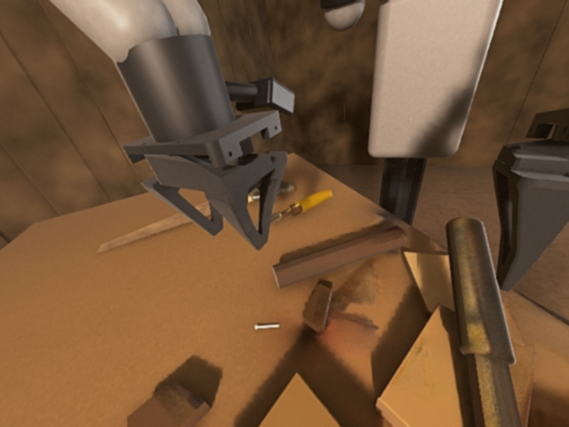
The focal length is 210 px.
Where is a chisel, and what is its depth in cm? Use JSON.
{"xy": [314, 198], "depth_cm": 47.4}
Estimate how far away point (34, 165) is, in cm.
90.7
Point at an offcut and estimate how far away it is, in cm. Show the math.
Pixel: (320, 299)
Endpoints: (311, 328), (321, 284)
Apparent size = sqrt((321 - 311)^2 + (328 - 284)^2) = 45 px
Actual size ≈ 6.1 cm
Depth = focal length * actual size / apparent size = 210 * 6.1 / 45 = 28.5 cm
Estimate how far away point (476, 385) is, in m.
0.16
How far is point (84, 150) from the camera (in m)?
1.05
